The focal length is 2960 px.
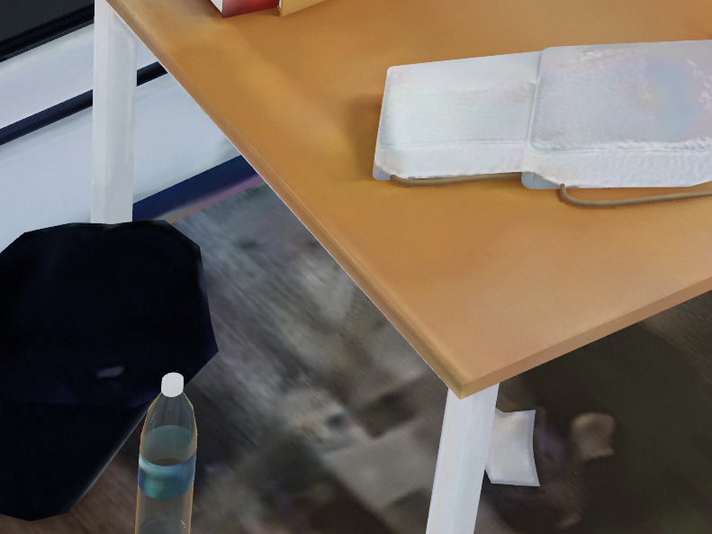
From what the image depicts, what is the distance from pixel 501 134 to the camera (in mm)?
4003

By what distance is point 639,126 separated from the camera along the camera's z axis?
158.47 inches

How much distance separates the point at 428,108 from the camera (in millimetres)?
4032

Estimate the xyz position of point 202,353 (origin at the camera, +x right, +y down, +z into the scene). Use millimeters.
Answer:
(-229, 129, 4415)

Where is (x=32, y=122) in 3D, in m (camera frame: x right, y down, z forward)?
(-0.535, -0.240, 4.893)

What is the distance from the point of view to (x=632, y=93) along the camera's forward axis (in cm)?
407.6

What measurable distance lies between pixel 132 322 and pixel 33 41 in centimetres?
62.6

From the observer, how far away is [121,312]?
436.1 centimetres

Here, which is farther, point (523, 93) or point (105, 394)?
point (105, 394)

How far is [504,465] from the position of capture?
470.5 cm

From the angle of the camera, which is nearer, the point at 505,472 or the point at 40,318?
the point at 40,318

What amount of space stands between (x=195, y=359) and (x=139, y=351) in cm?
9.0

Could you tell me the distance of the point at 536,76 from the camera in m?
4.099

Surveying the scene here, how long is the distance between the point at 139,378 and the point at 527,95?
747 millimetres

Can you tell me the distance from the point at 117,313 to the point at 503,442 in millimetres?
733

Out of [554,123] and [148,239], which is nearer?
[554,123]

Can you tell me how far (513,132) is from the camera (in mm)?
4008

